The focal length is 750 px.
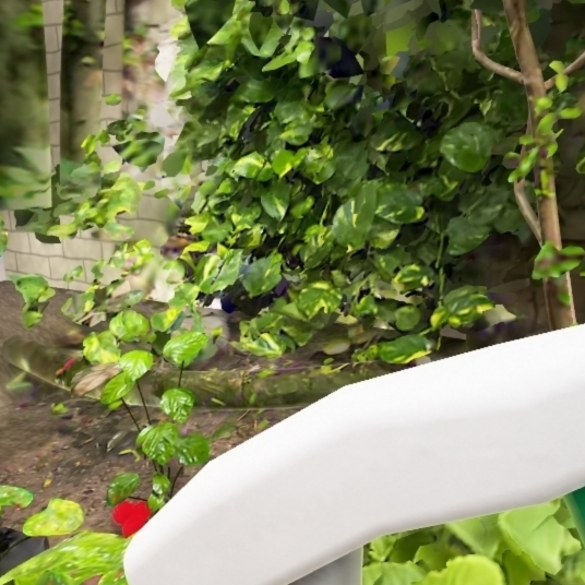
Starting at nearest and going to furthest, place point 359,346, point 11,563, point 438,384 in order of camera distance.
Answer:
point 438,384, point 11,563, point 359,346

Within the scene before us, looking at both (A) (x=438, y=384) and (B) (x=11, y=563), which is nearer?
(A) (x=438, y=384)

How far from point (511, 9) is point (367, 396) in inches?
36.20

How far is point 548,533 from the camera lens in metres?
0.33

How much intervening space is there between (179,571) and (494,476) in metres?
0.04

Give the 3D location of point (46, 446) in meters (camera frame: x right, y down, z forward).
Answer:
(-0.479, 0.301, 1.455)

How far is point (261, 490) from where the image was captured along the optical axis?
0.10 meters

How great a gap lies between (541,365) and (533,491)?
0.053ft

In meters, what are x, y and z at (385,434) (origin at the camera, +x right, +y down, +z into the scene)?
(0.012, 0.018, 0.095)

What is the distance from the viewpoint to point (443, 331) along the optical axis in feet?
6.53

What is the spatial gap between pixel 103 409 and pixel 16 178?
0.65 m

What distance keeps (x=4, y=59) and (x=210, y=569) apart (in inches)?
77.13

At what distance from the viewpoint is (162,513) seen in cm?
10.5

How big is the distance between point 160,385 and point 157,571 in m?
1.53

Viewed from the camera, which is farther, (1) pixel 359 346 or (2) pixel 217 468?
(1) pixel 359 346

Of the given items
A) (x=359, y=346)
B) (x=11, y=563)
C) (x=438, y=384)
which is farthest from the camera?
(x=359, y=346)

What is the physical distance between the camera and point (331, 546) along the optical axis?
9.9 centimetres

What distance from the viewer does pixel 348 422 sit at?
96 mm

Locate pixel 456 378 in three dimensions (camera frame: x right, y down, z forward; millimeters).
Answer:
(21, 11, 95)

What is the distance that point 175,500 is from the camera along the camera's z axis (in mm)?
105

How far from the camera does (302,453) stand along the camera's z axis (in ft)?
0.32

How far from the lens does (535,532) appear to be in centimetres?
33.9
